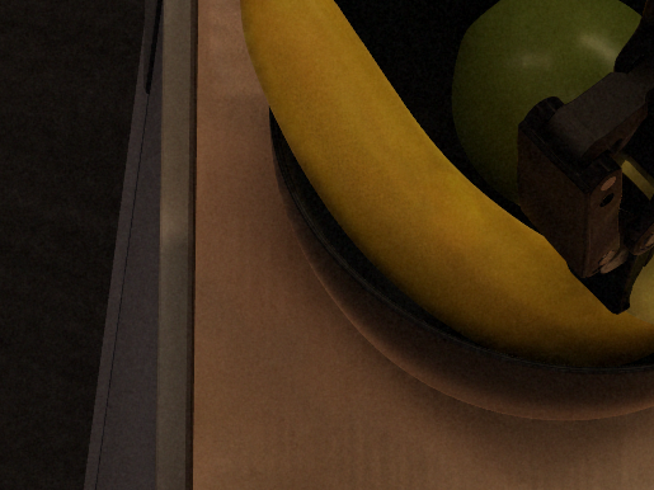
What distance separates point (x=316, y=103) from point (x=187, y=373)? Measure in metres. Round it.

0.1 meters

How far does the camera sit from point (x=187, y=373)?
(A) 0.7 meters
(B) 1.4 meters

B

How far does point (x=205, y=149) sit from point (x=625, y=268)?
(A) 0.3 meters
(B) 0.2 meters
(C) 0.4 meters
(D) 0.1 meters

B

Point (x=154, y=321): less than 0.8 meters from camera?
(A) No
(B) Yes

A

